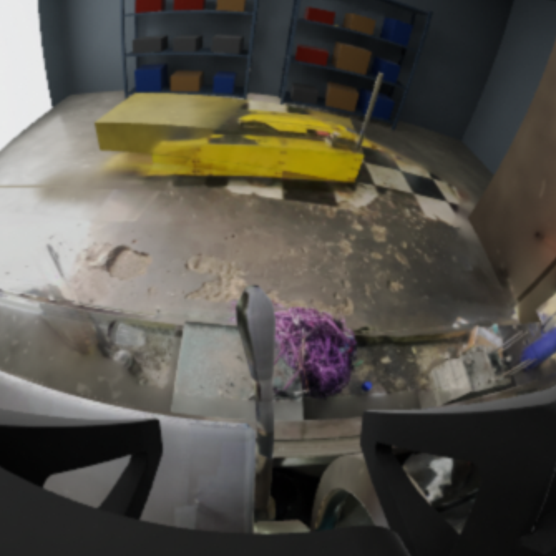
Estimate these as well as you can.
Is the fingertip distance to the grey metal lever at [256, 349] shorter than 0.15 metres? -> Yes
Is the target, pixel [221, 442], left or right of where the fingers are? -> left
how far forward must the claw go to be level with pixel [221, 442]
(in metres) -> Close to 0.028 metres.
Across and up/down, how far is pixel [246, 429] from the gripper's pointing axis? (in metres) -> The alignment correction needed for pixel [246, 429] in the gripper's own frame is 0.007 metres to the left and 0.014 metres down.
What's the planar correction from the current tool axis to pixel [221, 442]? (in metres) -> Shift 0.018 metres to the left and 0.019 metres down.
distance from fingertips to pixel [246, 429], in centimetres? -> That's about 3.8 centimetres.
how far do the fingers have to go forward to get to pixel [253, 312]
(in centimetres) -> Approximately 5.1 centimetres.
